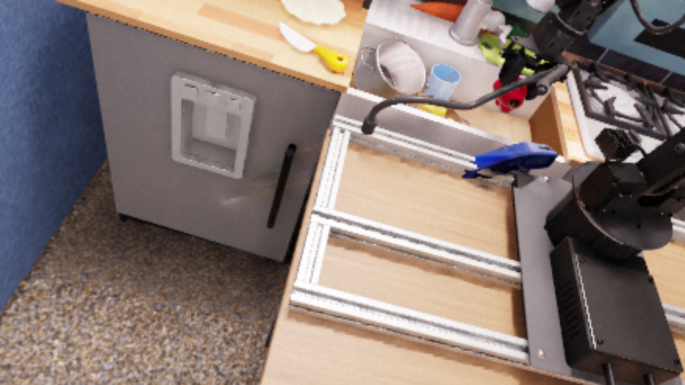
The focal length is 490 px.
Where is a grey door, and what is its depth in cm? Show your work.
Location: (210, 157)
Endpoints: (100, 110), (311, 178)
Span in the image = √((311 - 100)² + (178 - 110)²) = 222 px
Physical span ≈ 33.8 cm
Distance from the camera = focal length × physical span / span in the image = 490 × 33.8 / 222 = 74.6 cm
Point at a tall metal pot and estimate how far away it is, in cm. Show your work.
Location: (396, 74)
Endpoints: (355, 79), (422, 60)
Span in the image = √((422 - 355)² + (79 - 60)²) = 70 px
Physical span ≈ 10.9 cm
Distance from the camera = focal length × physical span / span in the image = 490 × 10.9 / 70 = 76.3 cm
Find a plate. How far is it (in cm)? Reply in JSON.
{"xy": [319, 0], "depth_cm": 74.3}
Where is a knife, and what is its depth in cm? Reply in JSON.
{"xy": [333, 63], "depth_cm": 63.7}
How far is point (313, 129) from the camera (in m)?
0.709
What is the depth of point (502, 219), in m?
0.564
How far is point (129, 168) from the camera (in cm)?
83.9
